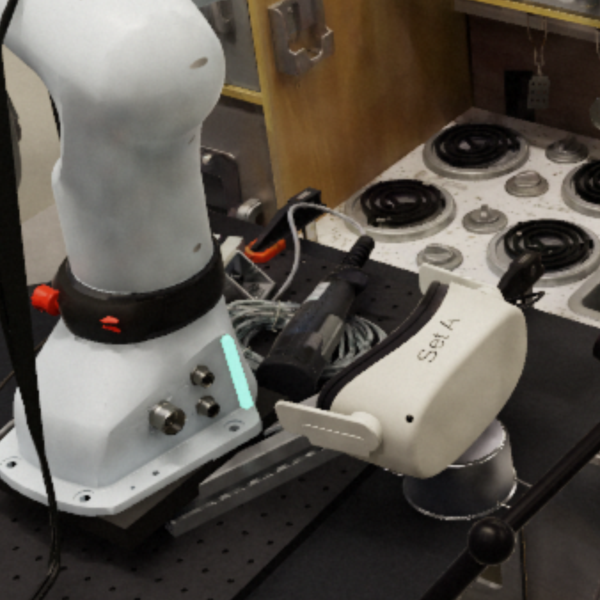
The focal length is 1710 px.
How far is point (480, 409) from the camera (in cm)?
134.9
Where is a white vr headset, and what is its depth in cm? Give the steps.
Location: (464, 352)
Opposite edges: (344, 452), (504, 300)
Size in the image = √((504 − 344)² + (452 − 300)²) = 221 px
Physical size ≈ 17.9 cm
Distance = focal length × physical size ÷ size in the image = 1710 × 17.9 ÷ 221 = 138.5 cm
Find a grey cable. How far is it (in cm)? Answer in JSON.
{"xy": [261, 311], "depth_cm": 159.3}
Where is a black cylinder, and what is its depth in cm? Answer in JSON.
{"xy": [318, 318], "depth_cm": 151.5}
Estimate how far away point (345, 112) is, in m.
2.025
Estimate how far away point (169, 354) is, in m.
1.319
